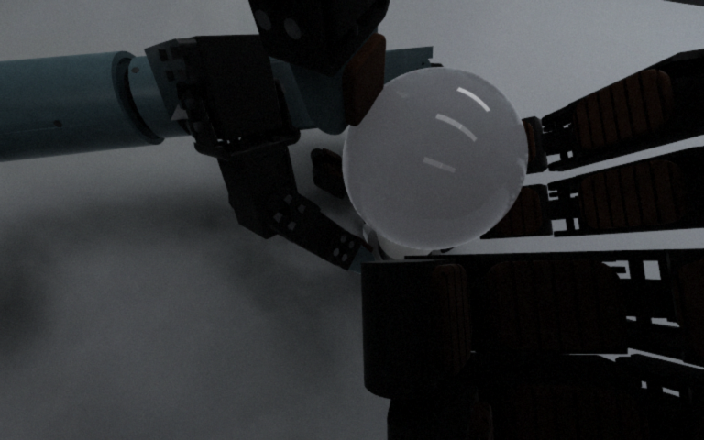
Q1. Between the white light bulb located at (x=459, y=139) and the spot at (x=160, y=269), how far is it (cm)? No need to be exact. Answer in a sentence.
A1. The distance separating the spot at (x=160, y=269) and the white light bulb located at (x=459, y=139) is roughly 23 cm.

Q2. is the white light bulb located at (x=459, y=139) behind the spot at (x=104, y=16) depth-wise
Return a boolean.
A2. false

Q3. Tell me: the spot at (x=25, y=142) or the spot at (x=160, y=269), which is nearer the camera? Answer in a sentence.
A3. The nearer to the camera, of the spot at (x=25, y=142) and the spot at (x=160, y=269), is the spot at (x=25, y=142).

